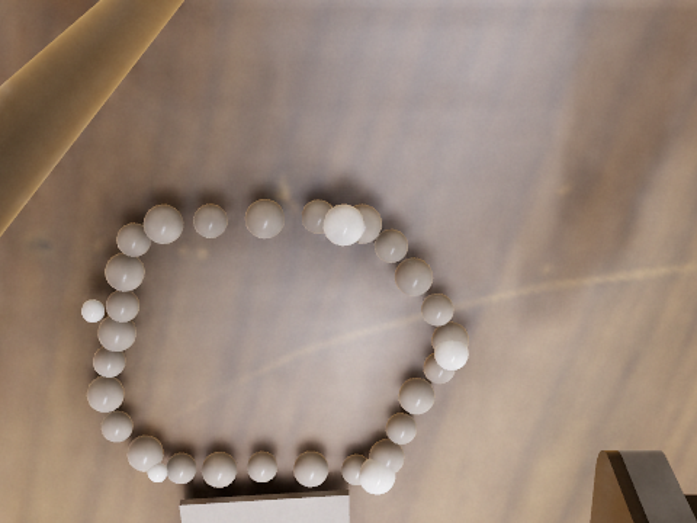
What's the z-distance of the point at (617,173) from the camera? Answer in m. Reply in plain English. From where the picture was taken, the point at (617,173) is about 0.156 m away.
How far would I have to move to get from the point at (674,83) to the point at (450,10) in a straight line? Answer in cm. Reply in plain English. The vector from the point at (674,83) to the point at (450,10) has a length of 3.3 cm.
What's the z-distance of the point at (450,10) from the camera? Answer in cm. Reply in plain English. The distance from the camera to the point at (450,10) is 14.6 cm.
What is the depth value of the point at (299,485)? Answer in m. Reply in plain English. From the viewpoint of this photo, the point at (299,485) is 0.180 m away.
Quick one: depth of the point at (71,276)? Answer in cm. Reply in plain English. From where the picture was taken, the point at (71,276) is about 16.3 cm away.
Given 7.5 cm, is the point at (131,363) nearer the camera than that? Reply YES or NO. NO
